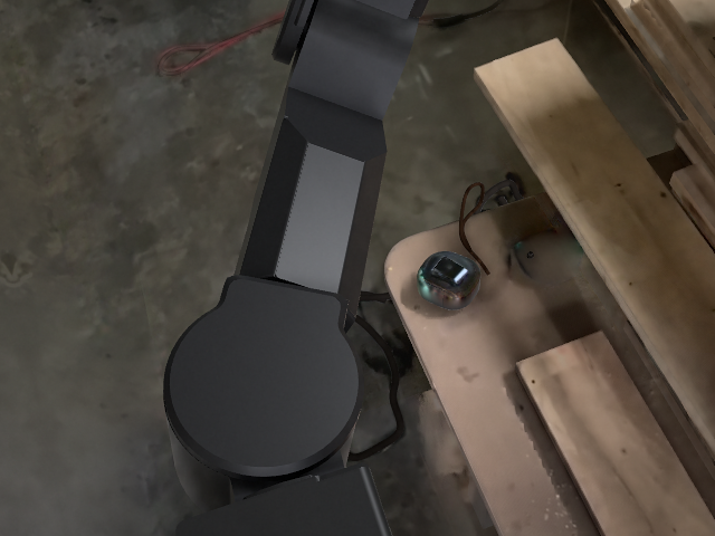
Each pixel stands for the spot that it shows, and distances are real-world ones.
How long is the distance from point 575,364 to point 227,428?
20.56 inches

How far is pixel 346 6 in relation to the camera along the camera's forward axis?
75.3 centimetres

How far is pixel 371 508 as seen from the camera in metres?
0.503

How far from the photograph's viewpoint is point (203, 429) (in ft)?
1.736

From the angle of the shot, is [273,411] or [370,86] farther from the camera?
[370,86]

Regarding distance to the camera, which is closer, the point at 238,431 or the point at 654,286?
the point at 238,431

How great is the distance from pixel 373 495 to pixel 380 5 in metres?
0.407

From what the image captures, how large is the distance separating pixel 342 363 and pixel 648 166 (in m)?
0.566

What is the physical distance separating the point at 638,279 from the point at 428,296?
22.3 centimetres

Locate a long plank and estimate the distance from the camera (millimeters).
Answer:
[593,206], 976 millimeters

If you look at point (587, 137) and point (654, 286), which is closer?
point (654, 286)

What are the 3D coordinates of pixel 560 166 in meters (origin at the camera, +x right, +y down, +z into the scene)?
(0.221, -0.110, 1.004)

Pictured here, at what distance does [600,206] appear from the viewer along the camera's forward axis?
0.976 meters

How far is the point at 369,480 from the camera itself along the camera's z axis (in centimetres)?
51.2

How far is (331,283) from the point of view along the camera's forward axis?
613mm

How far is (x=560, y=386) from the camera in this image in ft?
3.097

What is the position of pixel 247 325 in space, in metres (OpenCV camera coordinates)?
(-0.068, 0.036, 0.569)

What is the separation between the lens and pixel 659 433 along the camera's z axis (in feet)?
3.004
